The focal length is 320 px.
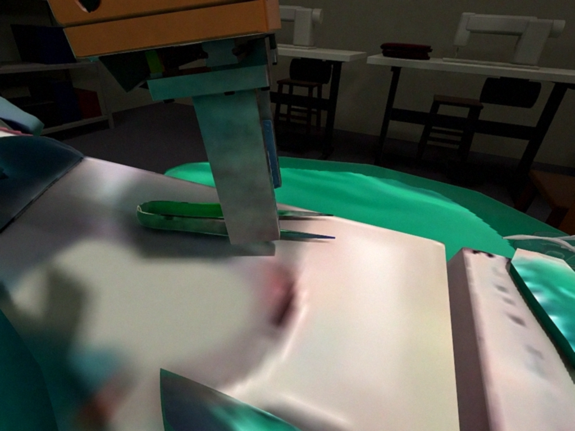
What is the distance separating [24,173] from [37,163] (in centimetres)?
1.5

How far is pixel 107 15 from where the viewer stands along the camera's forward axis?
0.065 meters

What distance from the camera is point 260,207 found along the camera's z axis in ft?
0.462

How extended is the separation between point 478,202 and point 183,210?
598 millimetres

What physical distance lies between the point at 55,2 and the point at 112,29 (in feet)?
0.036

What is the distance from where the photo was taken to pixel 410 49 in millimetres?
1776

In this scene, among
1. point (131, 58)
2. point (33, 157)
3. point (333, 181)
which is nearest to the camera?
point (131, 58)

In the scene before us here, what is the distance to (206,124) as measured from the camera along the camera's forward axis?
121 mm

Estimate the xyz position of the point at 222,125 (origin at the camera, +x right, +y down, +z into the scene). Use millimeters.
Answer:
(-25, -34, 121)

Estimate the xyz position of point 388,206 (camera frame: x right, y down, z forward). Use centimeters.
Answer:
(16.1, -1.4, 50.3)

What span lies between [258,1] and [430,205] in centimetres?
51.1

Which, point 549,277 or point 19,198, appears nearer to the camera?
point 549,277

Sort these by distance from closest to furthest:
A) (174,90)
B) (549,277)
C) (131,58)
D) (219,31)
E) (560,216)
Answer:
(219,31) < (174,90) < (131,58) < (549,277) < (560,216)

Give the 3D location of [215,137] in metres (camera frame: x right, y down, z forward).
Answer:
(-0.028, -0.030, 0.123)

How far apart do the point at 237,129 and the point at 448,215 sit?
1.506ft

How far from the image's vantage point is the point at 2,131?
29.4 cm

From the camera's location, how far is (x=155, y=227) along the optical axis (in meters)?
0.178

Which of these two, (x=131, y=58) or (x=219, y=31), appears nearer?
(x=219, y=31)

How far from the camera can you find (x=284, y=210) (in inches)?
7.64

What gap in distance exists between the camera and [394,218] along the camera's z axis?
476 mm

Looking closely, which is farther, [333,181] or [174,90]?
[333,181]

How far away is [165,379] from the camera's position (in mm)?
90

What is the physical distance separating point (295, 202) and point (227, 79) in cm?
42.0
